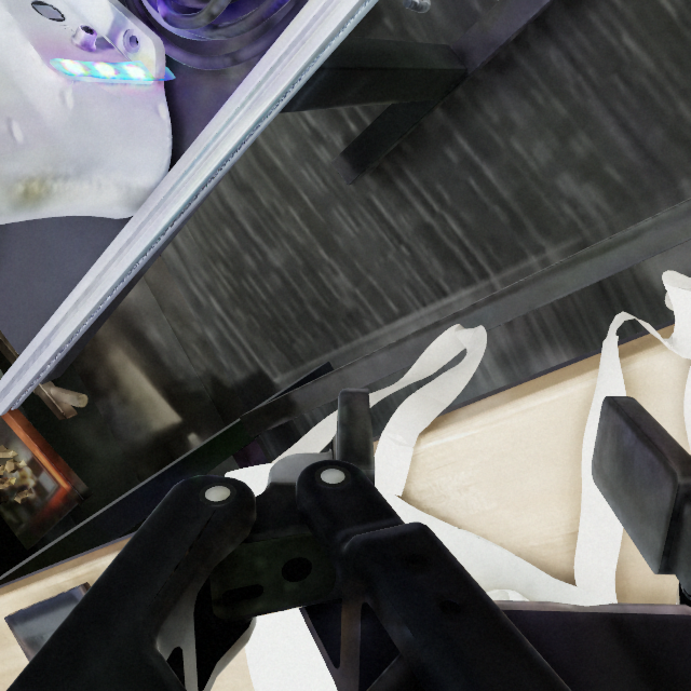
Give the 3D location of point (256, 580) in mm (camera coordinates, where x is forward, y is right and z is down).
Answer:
(114, -14, 37)

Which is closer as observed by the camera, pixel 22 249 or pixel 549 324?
pixel 22 249

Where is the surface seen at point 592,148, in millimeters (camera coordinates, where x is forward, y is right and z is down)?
(1274, 437, -349)

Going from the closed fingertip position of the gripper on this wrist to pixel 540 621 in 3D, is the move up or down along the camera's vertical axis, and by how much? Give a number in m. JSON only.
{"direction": "down", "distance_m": 0.017}

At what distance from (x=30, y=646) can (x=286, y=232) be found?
113.1 centimetres

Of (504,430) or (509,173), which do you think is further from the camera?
(509,173)

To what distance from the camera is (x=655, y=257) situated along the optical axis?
4.203 ft

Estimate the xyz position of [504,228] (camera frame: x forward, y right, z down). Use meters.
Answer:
(1.399, 0.309, -0.228)

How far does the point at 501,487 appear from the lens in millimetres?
412

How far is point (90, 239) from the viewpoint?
642 mm

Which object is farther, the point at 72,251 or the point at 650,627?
the point at 72,251

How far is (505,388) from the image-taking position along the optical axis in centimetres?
50.4

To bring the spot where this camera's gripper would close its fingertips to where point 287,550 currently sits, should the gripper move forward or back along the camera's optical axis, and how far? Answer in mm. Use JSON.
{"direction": "back", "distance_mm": 55}

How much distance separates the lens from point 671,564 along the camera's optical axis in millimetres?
132

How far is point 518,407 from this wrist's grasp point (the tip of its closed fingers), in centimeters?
23.1

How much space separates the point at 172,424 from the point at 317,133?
2.873 ft

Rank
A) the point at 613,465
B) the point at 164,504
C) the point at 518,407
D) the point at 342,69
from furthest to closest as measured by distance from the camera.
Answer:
the point at 342,69 → the point at 518,407 → the point at 613,465 → the point at 164,504

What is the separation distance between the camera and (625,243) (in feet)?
3.182

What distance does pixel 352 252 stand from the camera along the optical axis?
1585 mm

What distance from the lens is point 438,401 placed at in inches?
17.75

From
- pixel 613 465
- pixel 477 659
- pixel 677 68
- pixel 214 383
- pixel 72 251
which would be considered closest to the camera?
pixel 477 659

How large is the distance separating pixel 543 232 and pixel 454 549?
1.041 metres

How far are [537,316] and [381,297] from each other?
34.4cm

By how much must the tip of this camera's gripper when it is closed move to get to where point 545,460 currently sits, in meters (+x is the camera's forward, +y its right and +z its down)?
(0.224, 0.078, 0.045)

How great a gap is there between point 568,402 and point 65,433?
1829 mm

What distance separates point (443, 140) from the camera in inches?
55.22

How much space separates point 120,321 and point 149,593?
1.898 m
